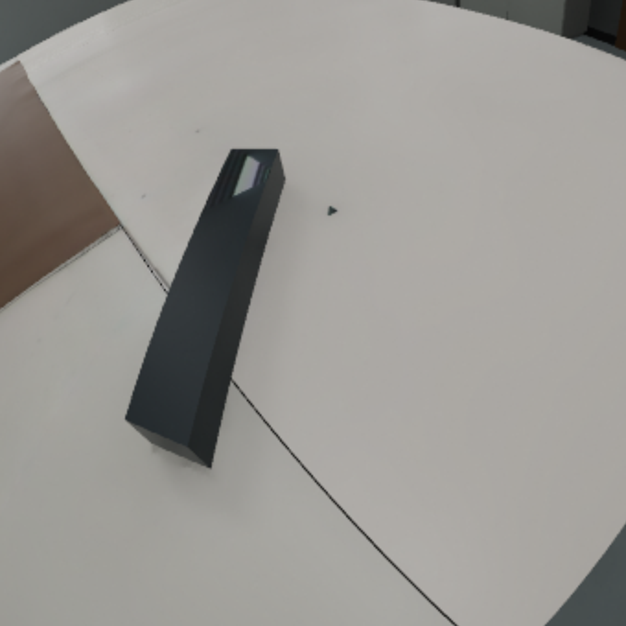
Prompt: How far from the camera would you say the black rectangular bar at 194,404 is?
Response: The distance from the camera to the black rectangular bar at 194,404 is 0.255 metres.

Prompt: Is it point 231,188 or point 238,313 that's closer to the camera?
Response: Weighing point 231,188 against point 238,313 for camera distance, the nearer is point 238,313.

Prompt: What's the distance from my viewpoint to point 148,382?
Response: The camera depth at point 148,382 is 0.270 metres.

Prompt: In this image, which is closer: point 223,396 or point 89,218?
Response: Of point 223,396 and point 89,218, the camera is closer to point 223,396.

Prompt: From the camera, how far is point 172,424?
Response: The image puts point 172,424 at a depth of 0.248 metres.

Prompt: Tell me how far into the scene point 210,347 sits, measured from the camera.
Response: The depth of point 210,347 is 0.278 metres.

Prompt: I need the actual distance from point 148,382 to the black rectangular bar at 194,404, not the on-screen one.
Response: Point 148,382 and the black rectangular bar at 194,404 sit about 0.038 metres from each other.

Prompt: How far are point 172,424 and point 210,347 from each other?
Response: The segment joining point 172,424 and point 210,347 has a length of 0.055 metres.

